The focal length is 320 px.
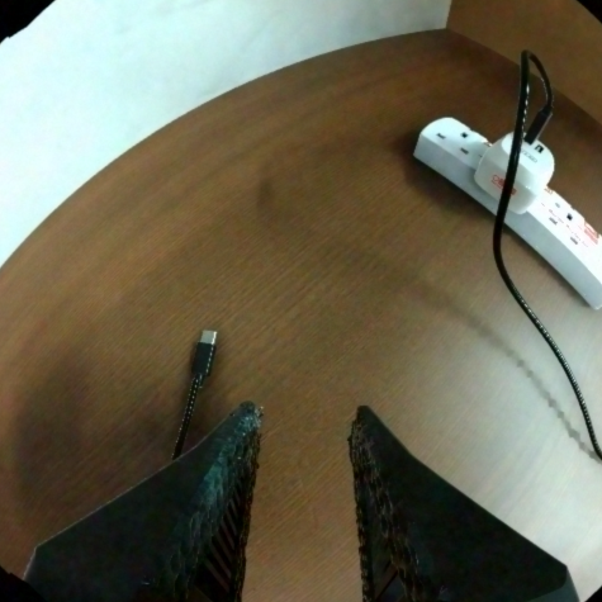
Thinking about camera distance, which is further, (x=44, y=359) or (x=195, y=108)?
(x=195, y=108)

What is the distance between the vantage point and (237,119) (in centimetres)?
26.6

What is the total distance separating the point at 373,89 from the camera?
0.289m

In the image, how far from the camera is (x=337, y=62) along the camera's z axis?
0.320 meters

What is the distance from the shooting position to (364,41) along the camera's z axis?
355 millimetres

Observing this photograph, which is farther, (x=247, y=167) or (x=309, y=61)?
(x=309, y=61)

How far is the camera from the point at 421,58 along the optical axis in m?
0.337

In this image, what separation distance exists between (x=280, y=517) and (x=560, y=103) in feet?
2.041

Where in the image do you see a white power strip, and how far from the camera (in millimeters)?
(560, 242), 175 millimeters

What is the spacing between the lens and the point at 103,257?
207 millimetres

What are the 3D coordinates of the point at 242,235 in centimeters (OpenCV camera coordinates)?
(-3.8, -4.3, 20.8)

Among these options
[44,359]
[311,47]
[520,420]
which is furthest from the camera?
[311,47]

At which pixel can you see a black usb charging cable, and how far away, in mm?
(520, 127), 92 mm

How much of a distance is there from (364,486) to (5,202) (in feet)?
1.062

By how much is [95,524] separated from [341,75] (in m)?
0.401

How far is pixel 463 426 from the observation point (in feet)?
0.499

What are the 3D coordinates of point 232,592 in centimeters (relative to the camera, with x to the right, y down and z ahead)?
(-1.9, 7.2, 5.6)

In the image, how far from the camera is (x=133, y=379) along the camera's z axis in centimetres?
16.9

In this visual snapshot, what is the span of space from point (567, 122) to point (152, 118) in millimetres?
517
